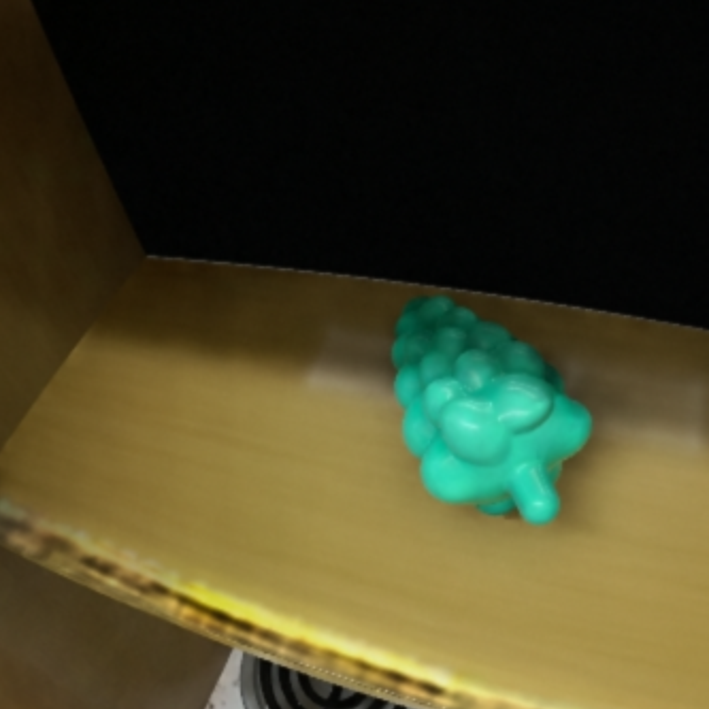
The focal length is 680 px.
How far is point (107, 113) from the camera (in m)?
0.217
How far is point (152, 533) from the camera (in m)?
0.187
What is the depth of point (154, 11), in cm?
17.7
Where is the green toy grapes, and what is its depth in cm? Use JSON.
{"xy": [471, 414], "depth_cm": 14.7}
